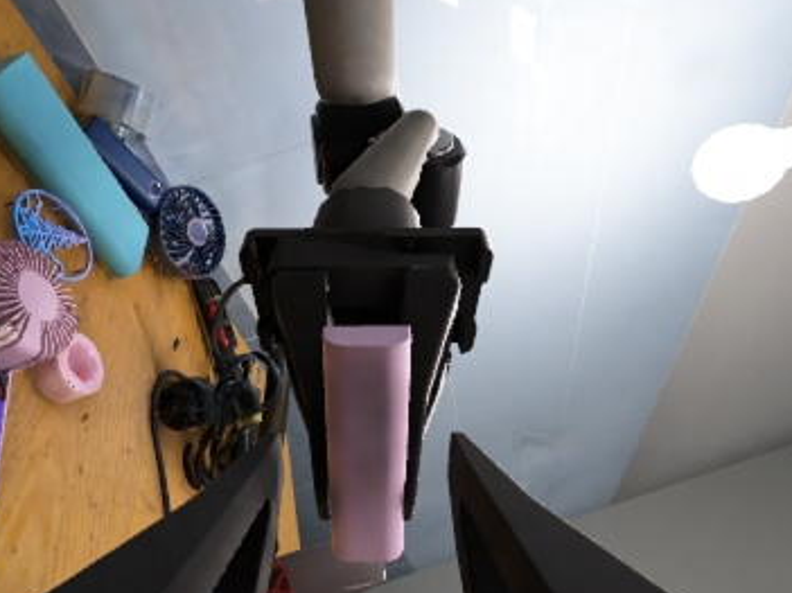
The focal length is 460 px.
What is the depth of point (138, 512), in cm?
33.5
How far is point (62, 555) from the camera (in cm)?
25.7
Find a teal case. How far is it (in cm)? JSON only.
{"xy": [30, 125], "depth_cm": 31.8}
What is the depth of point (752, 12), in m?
0.59
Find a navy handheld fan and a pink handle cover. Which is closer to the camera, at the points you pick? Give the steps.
Navy handheld fan: pixel (143, 190), depth ≈ 45.3 cm
Pink handle cover: pixel (368, 406), depth ≈ 11.8 cm
Compare the depths: 11.8 < 45.3
Closer to the camera: pink handle cover
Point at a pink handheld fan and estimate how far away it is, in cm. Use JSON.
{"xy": [28, 319], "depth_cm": 23.9}
